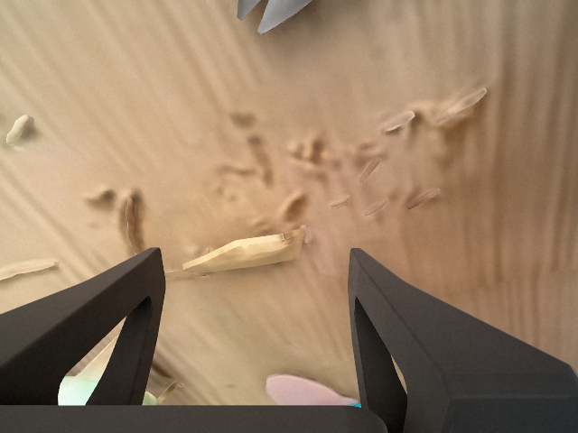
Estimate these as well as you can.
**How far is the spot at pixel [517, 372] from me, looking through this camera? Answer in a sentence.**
The spot at pixel [517, 372] has a depth from the camera of 2.6 inches.

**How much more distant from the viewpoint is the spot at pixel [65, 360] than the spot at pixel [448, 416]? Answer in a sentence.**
From the camera, the spot at pixel [65, 360] is more distant than the spot at pixel [448, 416] by 0.8 inches.

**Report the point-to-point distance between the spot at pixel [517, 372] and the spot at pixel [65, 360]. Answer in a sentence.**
The spot at pixel [517, 372] and the spot at pixel [65, 360] are 2.8 inches apart.

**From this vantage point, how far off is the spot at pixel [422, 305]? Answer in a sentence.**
Looking through the camera, the spot at pixel [422, 305] is about 3.6 inches away.

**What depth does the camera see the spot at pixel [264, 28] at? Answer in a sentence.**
The distance from the camera to the spot at pixel [264, 28] comes out to 3.8 inches.

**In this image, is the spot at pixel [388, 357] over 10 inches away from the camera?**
no

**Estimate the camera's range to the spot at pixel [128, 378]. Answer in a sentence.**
The spot at pixel [128, 378] lies at roughly 4.7 inches from the camera.

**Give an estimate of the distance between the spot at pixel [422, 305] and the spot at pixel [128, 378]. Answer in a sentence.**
Measured point to point, the spot at pixel [422, 305] and the spot at pixel [128, 378] are 2.8 inches apart.

